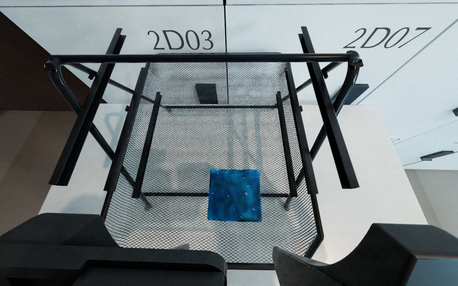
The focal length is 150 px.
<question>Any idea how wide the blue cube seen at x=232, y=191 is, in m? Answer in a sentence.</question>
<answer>The breadth of the blue cube seen at x=232, y=191 is about 0.058 metres.</answer>
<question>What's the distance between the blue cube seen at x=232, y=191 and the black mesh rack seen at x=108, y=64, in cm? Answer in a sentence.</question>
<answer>A straight line from the blue cube seen at x=232, y=191 to the black mesh rack seen at x=108, y=64 would be 23.5 centimetres long.</answer>
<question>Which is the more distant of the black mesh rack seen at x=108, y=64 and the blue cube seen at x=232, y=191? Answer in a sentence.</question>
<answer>In this photo, of the black mesh rack seen at x=108, y=64 and the blue cube seen at x=232, y=191, the more distant one is the black mesh rack.</answer>
